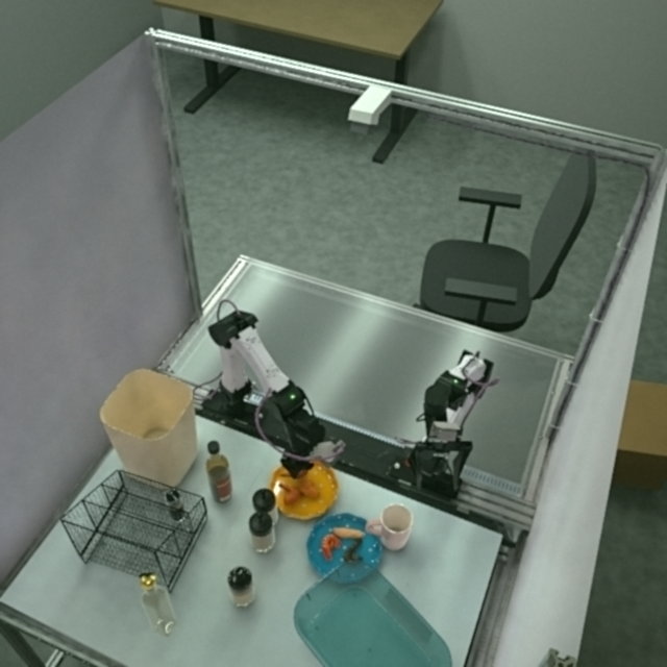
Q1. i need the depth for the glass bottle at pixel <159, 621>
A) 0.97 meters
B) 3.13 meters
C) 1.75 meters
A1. C

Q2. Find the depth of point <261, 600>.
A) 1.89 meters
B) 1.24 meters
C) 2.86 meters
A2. A

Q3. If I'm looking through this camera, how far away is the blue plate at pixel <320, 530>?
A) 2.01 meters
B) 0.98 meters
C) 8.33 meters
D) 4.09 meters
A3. A

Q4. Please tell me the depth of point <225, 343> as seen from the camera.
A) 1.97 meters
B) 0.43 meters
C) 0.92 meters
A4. A

